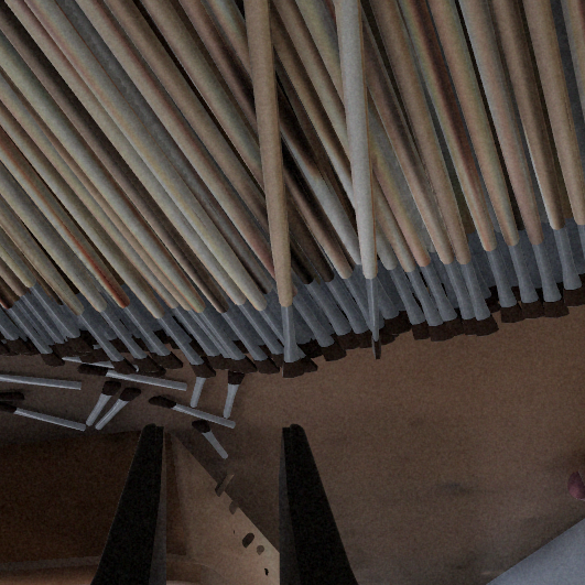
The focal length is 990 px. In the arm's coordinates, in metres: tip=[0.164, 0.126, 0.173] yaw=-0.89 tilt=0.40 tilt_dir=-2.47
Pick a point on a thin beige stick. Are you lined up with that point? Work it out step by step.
Thin beige stick: at (358, 152)
Going straight down, the gripper lands at: (221, 52)
Gap right in the picture ≈ 0.027 m
Gap up in the picture ≈ -0.023 m
Picture right, in the arm's axes = (cos(yaw), sin(yaw)) = (cos(-0.89), sin(-0.89)) = (0.629, -0.777)
Picture up, in the arm's axes = (-sin(yaw), cos(yaw)) = (0.777, 0.629)
Move = gap right * picture right + gap up * picture up = 0.027 * (0.629, -0.777) + (-0.023) * (0.777, 0.629) = (-0.001, -0.035) m
Target = tip + move = (0.164, 0.126) + (-0.001, -0.035) = (0.163, 0.091) m
Distance to move = sqrt((-0.001)^2 + (-0.035)^2) = 0.035 m
Lined up (within 0.02 m)? 0.035 >= 0.02, so no
